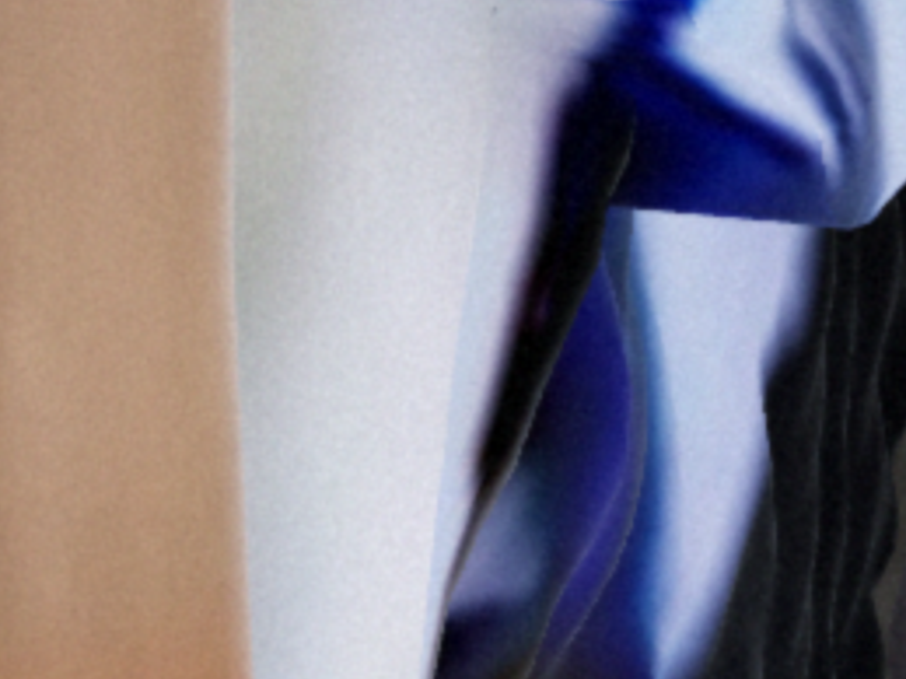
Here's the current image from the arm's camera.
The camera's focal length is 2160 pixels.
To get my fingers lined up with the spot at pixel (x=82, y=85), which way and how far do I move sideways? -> Left by 8 millimetres.
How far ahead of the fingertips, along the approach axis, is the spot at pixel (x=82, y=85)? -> About 42 millimetres.
